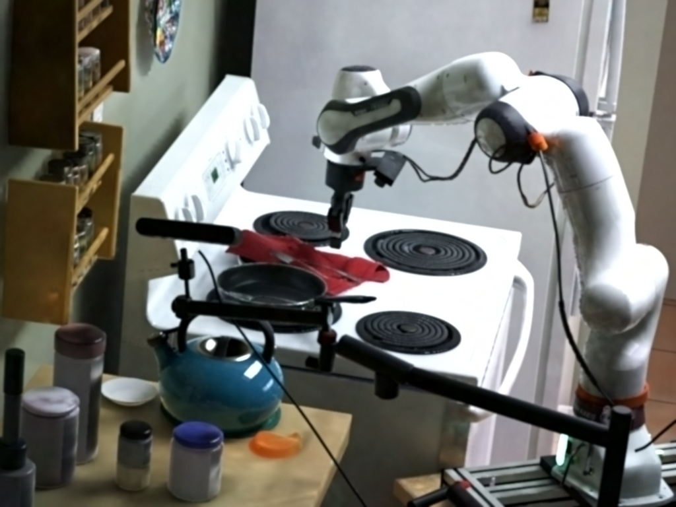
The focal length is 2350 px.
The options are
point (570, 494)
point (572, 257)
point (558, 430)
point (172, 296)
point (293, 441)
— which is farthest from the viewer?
point (572, 257)

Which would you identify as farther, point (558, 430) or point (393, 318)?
point (393, 318)

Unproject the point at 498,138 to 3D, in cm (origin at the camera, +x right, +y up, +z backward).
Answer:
(26.6, 18.9, -388.0)

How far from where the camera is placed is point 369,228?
185.93 inches

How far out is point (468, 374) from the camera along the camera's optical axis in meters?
4.076

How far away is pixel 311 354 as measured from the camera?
4.109 m

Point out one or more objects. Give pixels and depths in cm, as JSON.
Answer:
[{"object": "refrigerator door", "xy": [606, 32], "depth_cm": 481.5}, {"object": "kettle lid", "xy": [215, 346], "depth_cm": 382.1}, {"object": "jar", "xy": [134, 438], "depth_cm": 353.0}]

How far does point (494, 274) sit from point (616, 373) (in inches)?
25.79

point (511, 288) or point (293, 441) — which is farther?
point (511, 288)

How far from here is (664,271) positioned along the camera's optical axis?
396.9 cm

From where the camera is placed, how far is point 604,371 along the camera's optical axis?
12.929 ft

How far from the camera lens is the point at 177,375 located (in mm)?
3752

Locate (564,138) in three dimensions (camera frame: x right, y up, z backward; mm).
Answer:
(372, 190, -3862)

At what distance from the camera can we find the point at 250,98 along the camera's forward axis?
4.719m

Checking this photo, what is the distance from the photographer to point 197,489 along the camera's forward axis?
3.538 metres

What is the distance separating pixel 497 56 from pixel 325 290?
57.6cm

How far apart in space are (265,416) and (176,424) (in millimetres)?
144

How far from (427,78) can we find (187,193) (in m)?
0.487
